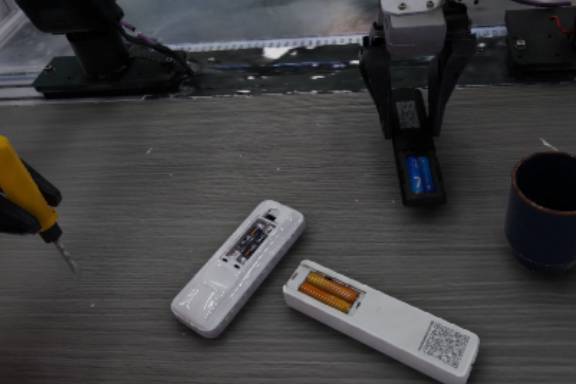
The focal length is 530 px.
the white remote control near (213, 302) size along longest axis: 12.9 cm.
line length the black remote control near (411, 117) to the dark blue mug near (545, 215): 19.2 cm.
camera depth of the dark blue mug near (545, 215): 37.2 cm.
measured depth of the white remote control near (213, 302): 42.0 cm.
